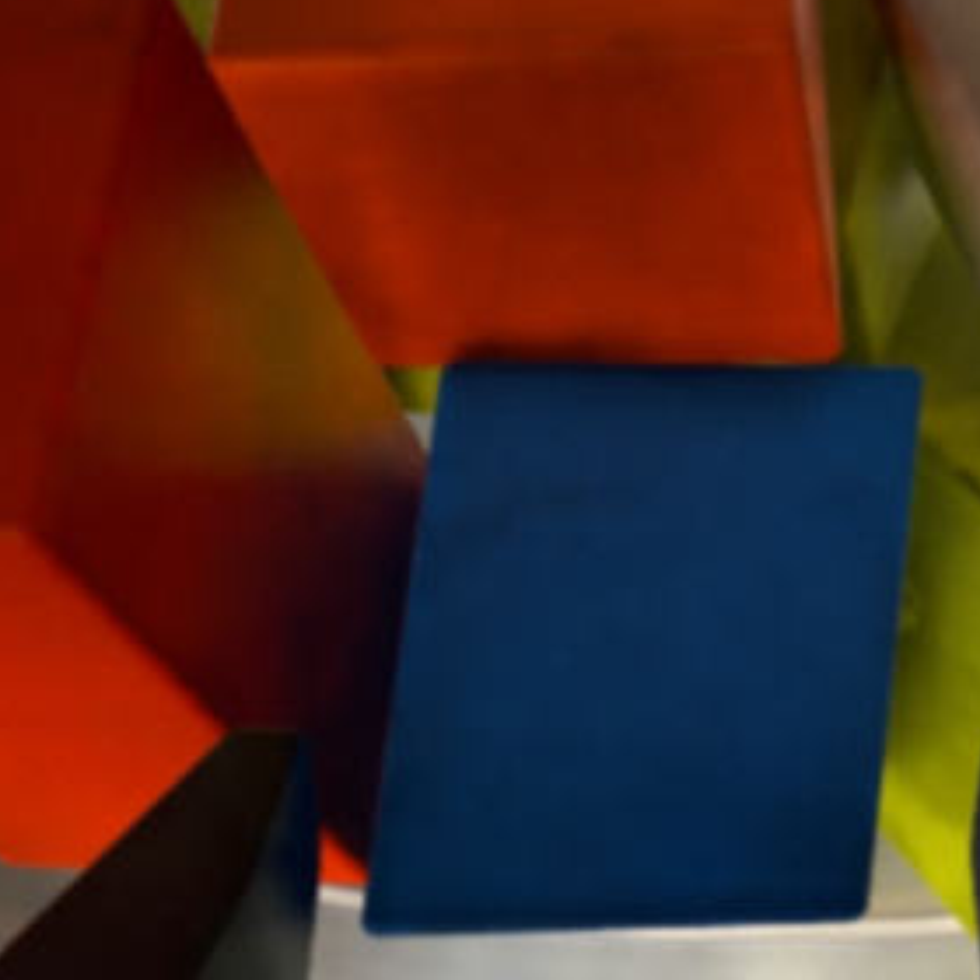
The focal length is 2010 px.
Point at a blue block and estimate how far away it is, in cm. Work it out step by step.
Position in the image: (666, 778)
Edge pixels: (614, 930), (672, 364)
Size in the image = sqrt((672 - 614)**2 + (930 - 364)**2) = 569 px
Physical size ~ 3.3 cm
Depth = focal length * physical size / size in the image = 2010 * 3.3 / 569 = 11.7 cm
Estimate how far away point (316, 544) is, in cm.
13.5
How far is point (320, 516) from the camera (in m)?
0.136
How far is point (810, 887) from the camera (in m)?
0.115
